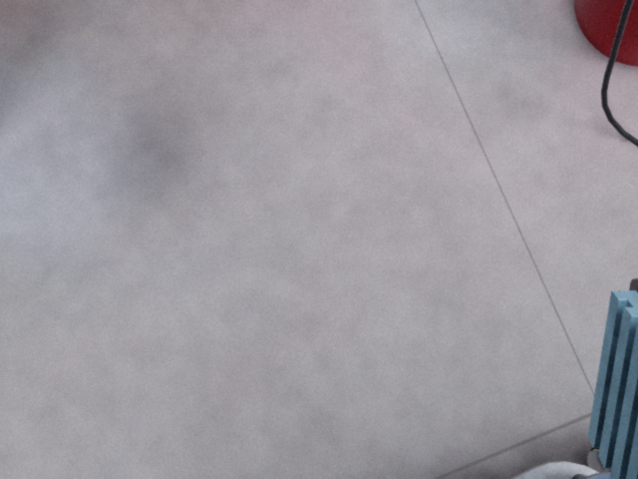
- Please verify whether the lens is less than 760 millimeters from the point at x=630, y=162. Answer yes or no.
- No.
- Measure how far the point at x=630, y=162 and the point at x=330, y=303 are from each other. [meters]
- 0.419 meters.
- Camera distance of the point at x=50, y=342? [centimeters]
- 100.0 centimeters.
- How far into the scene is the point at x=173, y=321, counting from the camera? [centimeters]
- 101.0 centimeters.
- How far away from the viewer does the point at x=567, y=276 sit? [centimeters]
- 104.0 centimeters.
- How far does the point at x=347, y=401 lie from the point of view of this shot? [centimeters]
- 100.1 centimeters.
